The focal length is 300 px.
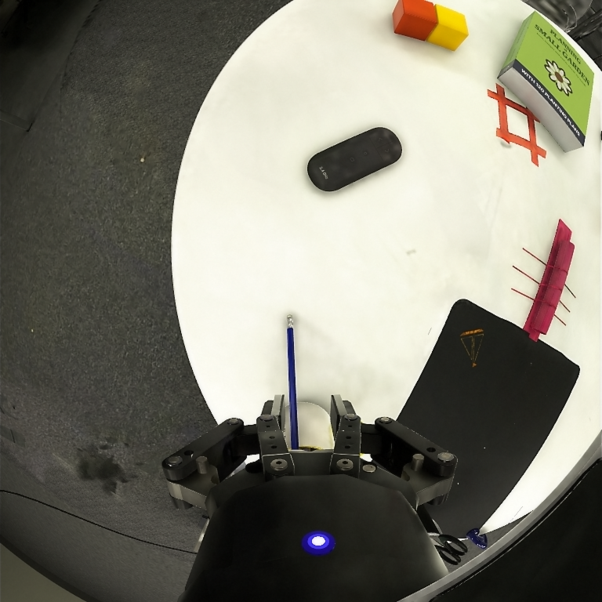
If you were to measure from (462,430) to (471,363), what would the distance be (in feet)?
0.373

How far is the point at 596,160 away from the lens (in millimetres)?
329

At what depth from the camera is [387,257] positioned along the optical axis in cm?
34.0

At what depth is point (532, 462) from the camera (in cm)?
41.3

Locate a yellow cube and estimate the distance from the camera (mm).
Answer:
(449, 22), 246 mm

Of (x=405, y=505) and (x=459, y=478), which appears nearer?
(x=405, y=505)

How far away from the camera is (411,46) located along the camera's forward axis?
29.7 cm

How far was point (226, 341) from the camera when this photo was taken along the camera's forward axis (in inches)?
13.64

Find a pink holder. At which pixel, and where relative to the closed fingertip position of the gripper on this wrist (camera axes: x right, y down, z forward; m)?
(554,291), offset (0.374, -0.090, 0.126)

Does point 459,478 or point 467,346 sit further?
point 459,478

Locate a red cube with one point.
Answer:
(410, 19)

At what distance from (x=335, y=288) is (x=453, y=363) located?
0.195 metres

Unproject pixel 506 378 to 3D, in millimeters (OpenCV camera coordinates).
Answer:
(317, 119, 373)

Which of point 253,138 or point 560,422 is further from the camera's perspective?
point 560,422

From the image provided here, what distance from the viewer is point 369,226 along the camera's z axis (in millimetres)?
334

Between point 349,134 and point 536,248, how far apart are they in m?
0.323

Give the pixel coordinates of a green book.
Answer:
[543, 66]

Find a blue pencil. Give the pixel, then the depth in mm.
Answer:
(291, 377), 298 mm

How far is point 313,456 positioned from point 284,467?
2.7 cm

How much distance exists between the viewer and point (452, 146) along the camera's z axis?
322 mm

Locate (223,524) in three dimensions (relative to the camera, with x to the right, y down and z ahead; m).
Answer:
(-0.021, 0.060, 0.063)

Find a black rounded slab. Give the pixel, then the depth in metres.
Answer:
(349, 154), 0.312 metres

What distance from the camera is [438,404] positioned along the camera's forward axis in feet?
1.218
